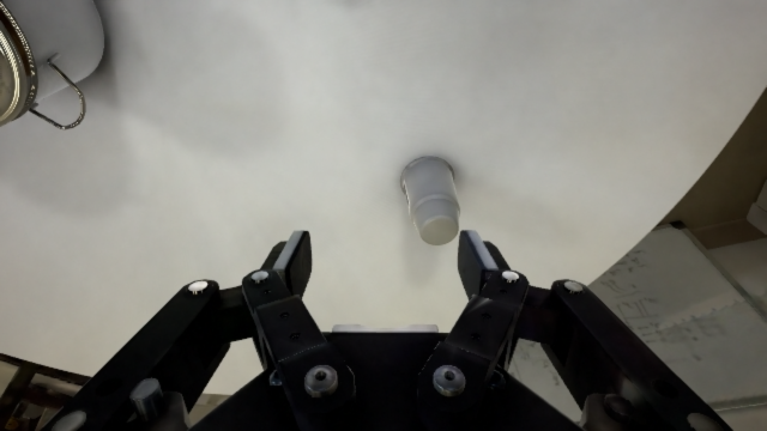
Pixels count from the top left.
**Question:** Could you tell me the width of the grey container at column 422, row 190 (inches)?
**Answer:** 1.5 in.

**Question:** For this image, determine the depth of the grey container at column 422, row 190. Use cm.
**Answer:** 26.6 cm.

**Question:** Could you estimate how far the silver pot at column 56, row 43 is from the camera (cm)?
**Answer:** 19.4 cm.

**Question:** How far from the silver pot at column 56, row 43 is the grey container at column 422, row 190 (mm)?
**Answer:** 232 mm.

